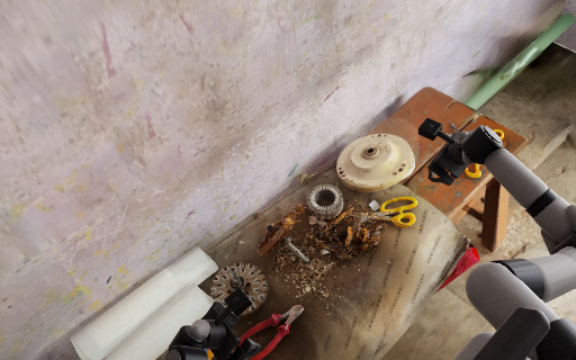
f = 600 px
Can you measure the cream fan motor casing located at [388, 161] to the yellow handled scissors located at [410, 216], in meters?

0.15 m.

Give me the depth of the yellow handled scissors located at [410, 216]. [meters]

1.51 m.

How far is the white tube located at [155, 297] from me, looking through this camera, in meters?

1.38 m.

